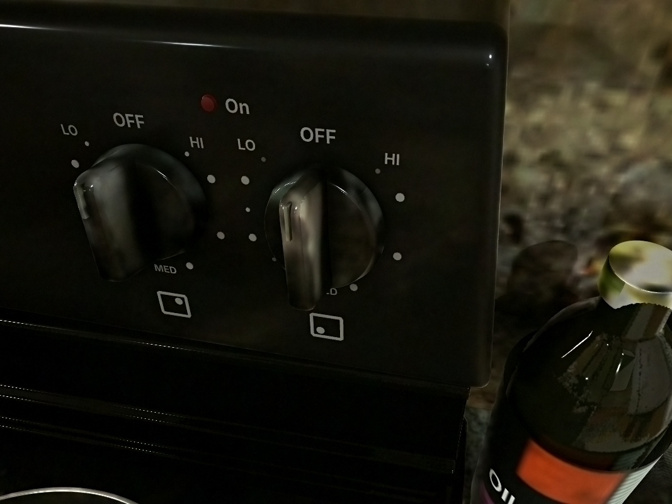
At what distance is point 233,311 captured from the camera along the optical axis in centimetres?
24.1

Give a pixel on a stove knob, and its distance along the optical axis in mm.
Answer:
[118, 196], 193 mm

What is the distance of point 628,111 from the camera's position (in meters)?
0.23

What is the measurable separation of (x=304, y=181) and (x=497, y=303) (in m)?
0.21

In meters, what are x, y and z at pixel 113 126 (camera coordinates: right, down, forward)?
(-0.085, -0.048, 0.204)

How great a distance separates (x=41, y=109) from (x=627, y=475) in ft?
0.98

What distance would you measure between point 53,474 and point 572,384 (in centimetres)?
34.6

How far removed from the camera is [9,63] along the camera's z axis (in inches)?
7.92

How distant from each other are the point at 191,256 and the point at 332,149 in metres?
0.08

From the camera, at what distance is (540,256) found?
1.009 feet

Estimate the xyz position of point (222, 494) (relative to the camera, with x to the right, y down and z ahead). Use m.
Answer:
(-0.075, 0.162, 0.354)

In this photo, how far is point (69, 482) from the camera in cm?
36.8

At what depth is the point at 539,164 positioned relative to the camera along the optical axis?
0.27 metres

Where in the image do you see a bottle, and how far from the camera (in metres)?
(572, 386), 0.232 metres

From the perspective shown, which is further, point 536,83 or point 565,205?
point 565,205

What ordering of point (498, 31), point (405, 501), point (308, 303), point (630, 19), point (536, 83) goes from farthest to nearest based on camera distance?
point (405, 501) > point (536, 83) > point (630, 19) > point (308, 303) > point (498, 31)

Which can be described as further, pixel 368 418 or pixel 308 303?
pixel 368 418

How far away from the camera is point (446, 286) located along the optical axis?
204 mm

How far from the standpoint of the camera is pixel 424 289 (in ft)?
0.68
